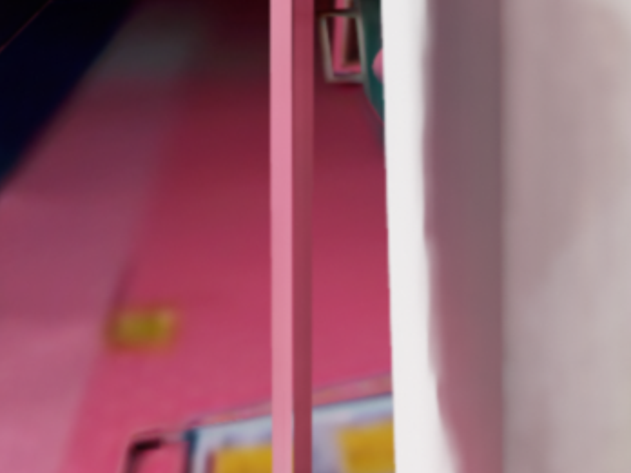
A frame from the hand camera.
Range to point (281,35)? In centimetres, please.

Maybe 8.6 cm.

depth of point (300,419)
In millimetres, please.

About 100 mm.

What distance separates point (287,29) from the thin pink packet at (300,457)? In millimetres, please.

I get 33 mm.

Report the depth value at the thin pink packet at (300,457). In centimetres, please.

The depth is 10.1 cm.

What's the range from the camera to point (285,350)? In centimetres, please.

Looks like 9.2 cm.

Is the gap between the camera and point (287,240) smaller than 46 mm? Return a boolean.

false

